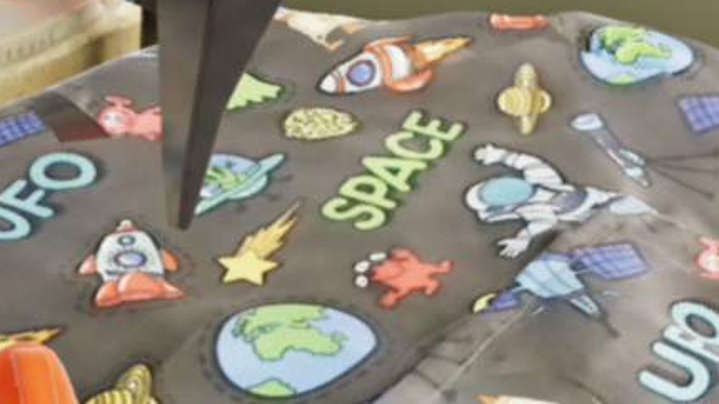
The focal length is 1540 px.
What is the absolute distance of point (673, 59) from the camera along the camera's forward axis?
0.514 metres

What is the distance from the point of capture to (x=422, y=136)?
1.608 ft

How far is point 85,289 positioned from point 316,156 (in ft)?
0.311

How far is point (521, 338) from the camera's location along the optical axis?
1.267ft

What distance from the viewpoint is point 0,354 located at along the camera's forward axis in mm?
361

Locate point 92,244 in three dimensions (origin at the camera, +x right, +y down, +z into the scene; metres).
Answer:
(-0.072, 0.012, 0.429)

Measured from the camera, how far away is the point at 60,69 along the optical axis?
58.2 centimetres

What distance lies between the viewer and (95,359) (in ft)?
1.275

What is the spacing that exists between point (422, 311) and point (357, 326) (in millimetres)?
18

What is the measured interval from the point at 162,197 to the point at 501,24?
0.481ft

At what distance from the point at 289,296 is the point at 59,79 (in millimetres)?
205

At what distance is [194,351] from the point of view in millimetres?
390

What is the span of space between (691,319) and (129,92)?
19.3 centimetres

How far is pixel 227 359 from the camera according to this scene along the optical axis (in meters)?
0.388

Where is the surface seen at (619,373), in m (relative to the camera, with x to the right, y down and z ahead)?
(0.065, 0.043, 0.381)

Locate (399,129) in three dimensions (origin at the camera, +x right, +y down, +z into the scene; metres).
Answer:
(0.013, -0.023, 0.493)

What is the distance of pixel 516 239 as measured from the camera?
1.421ft
